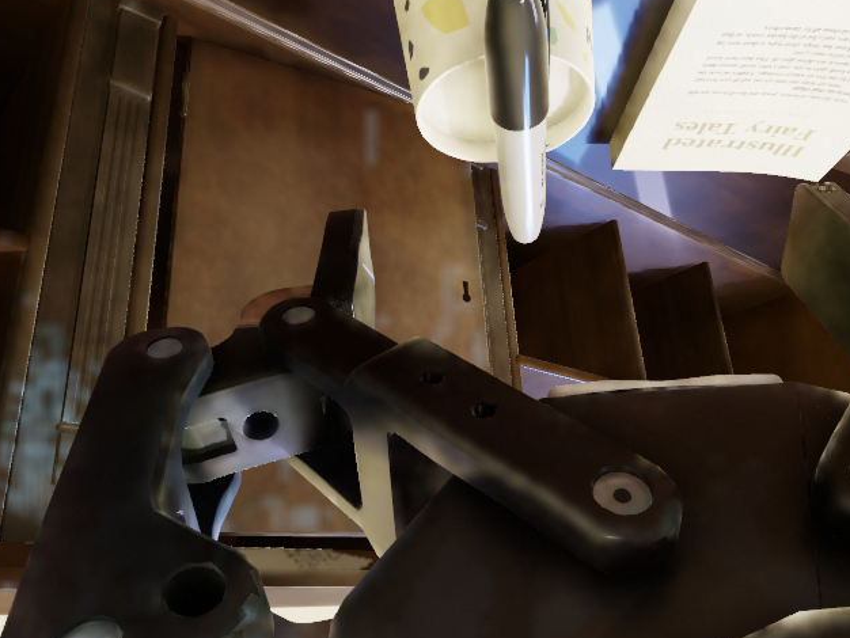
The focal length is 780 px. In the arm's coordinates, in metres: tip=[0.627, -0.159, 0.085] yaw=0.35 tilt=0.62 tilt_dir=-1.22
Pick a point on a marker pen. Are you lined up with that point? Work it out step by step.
Marker pen: at (523, 183)
Going straight down, the gripper lands at: (537, 5)
Error right in the image ≈ 0.002 m
Error up in the image ≈ -0.079 m
Image right, in the arm's axes = (cos(yaw), sin(yaw)) = (cos(0.35), sin(0.35)) = (0.939, 0.343)
Image up, in the arm's axes = (-sin(yaw), cos(yaw)) = (-0.343, 0.939)
Move = error right * image right + error up * image up = 0.002 * (0.939, 0.343) + (-0.079) * (-0.343, 0.939) = (0.029, -0.073) m
Goal = tip + move = (0.627, -0.159) + (0.029, -0.073) = (0.656, -0.232) m
Distance to move = sqrt(0.029^2 + (-0.073)^2) = 0.079 m
Lined up (within 0.02 m)? 0.079 >= 0.02, so no
